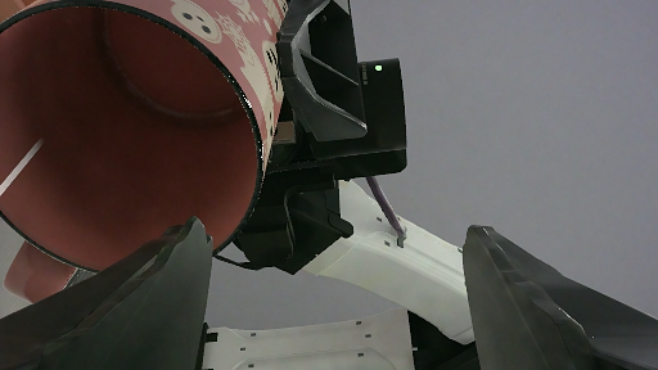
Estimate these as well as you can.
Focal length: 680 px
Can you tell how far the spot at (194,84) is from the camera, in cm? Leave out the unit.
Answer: 29.8
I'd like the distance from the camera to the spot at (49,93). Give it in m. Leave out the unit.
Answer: 0.245
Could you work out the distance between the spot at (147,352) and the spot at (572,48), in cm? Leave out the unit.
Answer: 84.9
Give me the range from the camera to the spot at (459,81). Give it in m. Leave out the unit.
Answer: 0.878
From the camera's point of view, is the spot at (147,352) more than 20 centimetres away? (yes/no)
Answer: no
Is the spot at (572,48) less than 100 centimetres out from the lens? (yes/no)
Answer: yes
